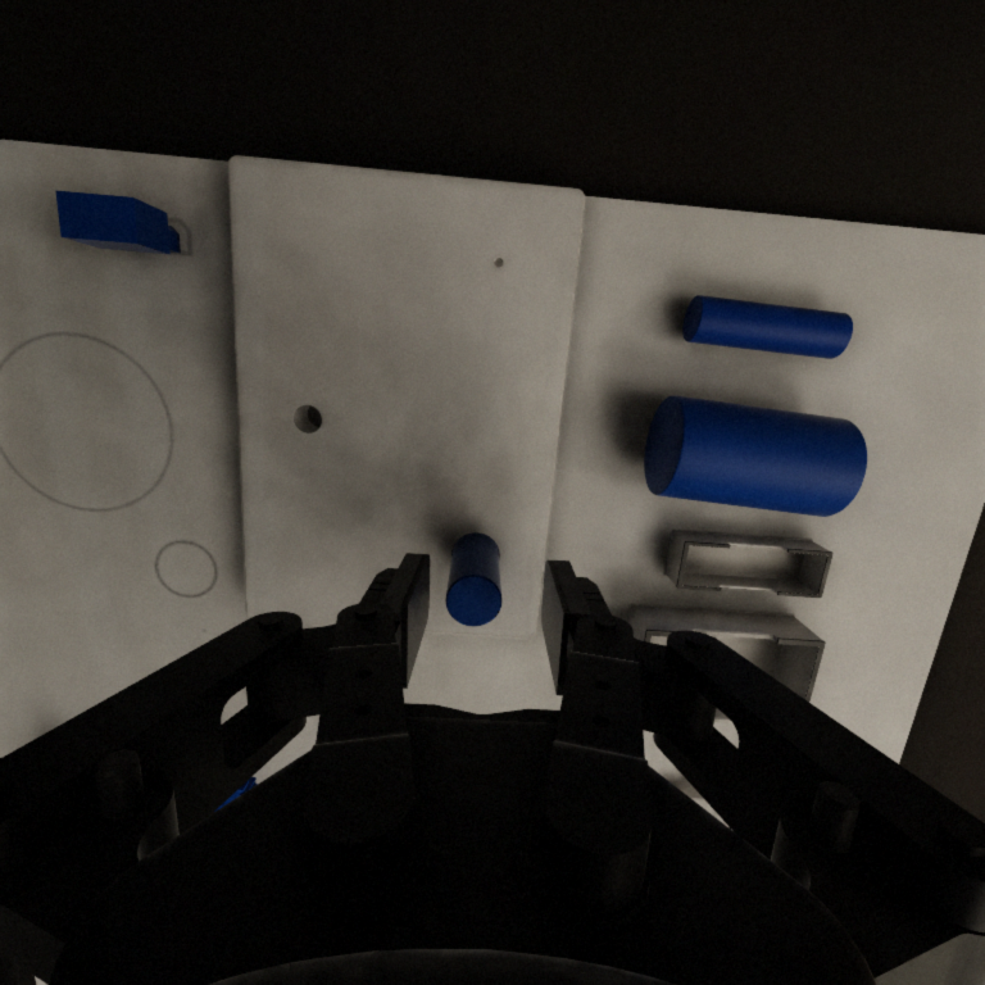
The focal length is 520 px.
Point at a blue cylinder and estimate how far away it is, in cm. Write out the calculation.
Position in the image: (466, 602)
Edge pixels: (448, 579), (499, 579)
Size in pixels = 499 - 448 = 51 px
Real size: about 1.5 cm
Depth = focal length * real size / size in pixels = 520 * 1.5 / 51 = 15.3 cm
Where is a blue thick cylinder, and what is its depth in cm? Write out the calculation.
Position in the image: (785, 457)
Edge pixels: (749, 507), (762, 407)
Size in pixels = sqrt((762 - 749)^2 + (507 - 407)^2) = 101 px
Real size: about 3.2 cm
Depth = focal length * real size / size in pixels = 520 * 3.2 / 101 = 16.5 cm
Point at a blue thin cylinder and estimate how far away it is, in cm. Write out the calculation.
Position in the image: (798, 330)
Edge pixels: (685, 317), (851, 338)
Size in pixels = sqrt((851 - 685)^2 + (338 - 317)^2) = 167 px
Real size: about 5.2 cm
Depth = focal length * real size / size in pixels = 520 * 5.2 / 167 = 16.2 cm
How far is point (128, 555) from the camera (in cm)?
19.6
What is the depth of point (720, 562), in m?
0.201
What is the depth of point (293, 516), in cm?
17.9
